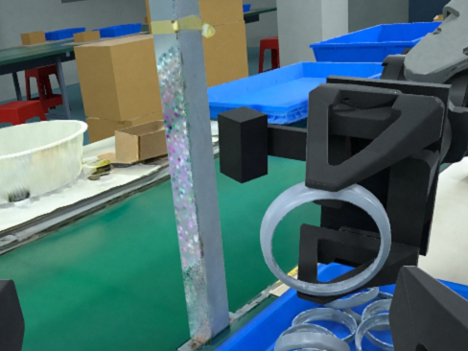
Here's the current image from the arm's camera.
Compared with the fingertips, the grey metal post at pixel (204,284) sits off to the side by 0.5 inches right.
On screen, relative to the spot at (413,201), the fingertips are lower.
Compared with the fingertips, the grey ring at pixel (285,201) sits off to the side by 1.6 inches right.
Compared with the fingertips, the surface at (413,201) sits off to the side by 4.6 inches right.
